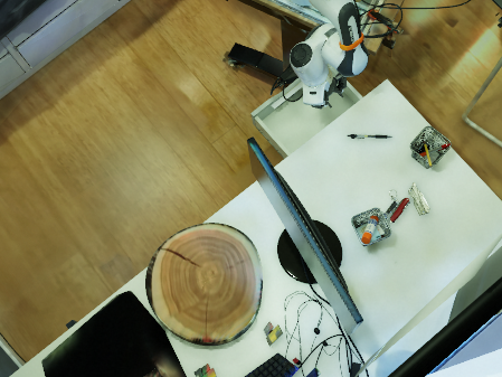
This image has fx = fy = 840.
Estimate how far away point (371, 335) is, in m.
2.474
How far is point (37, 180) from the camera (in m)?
3.495
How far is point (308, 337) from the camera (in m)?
2.487
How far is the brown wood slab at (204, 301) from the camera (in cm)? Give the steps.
True size ≈ 36.0 cm
Endpoints: (204, 224), (204, 345)
Size in the image = 345 - 224 = 121 px
Distance = focal length · true size / size in the image = 840 · 36.0 / 121 = 249.9 cm
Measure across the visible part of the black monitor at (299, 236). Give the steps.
True size ≈ 16.6 cm
Endpoints: (277, 256), (318, 221)
Size in the image = √((318 - 277)² + (256 - 221)²) = 54 px
